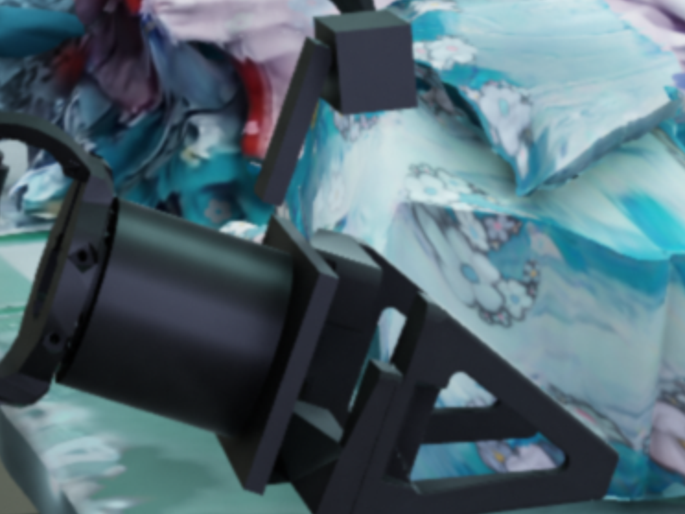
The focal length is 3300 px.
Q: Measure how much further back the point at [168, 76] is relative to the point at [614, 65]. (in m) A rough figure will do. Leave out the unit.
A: 0.5
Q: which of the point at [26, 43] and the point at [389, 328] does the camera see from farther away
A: point at [26, 43]
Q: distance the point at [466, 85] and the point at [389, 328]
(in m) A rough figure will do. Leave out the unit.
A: 0.1
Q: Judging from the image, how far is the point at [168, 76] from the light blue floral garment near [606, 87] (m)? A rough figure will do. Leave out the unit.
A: 0.5
